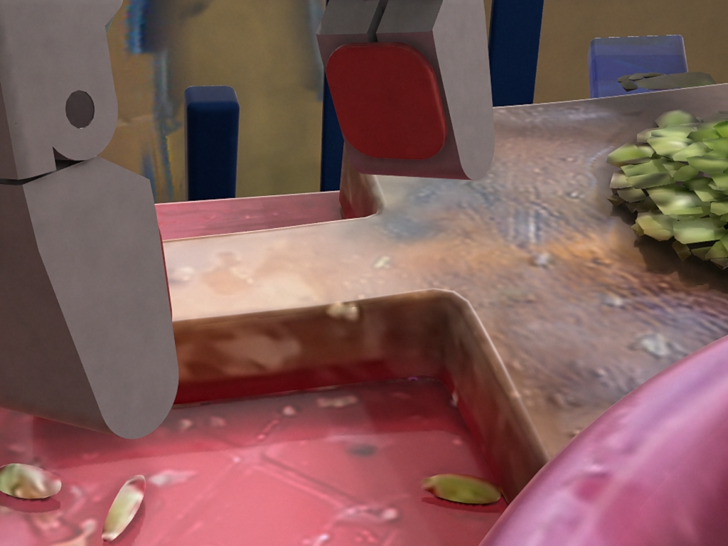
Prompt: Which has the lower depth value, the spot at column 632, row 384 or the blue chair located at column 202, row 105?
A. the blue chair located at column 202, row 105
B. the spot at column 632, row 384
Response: B

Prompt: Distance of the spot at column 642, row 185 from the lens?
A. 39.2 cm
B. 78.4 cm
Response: A

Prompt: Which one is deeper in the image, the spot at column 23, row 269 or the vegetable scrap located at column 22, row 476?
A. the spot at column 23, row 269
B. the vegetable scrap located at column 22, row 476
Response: B

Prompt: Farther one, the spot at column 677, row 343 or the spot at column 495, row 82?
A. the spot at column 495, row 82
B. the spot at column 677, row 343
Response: A

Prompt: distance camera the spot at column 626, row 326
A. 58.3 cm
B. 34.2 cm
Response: B

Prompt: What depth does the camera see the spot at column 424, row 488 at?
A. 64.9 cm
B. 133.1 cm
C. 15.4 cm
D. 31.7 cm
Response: D

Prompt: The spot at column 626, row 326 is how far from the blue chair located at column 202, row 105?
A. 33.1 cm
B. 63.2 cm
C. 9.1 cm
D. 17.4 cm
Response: B

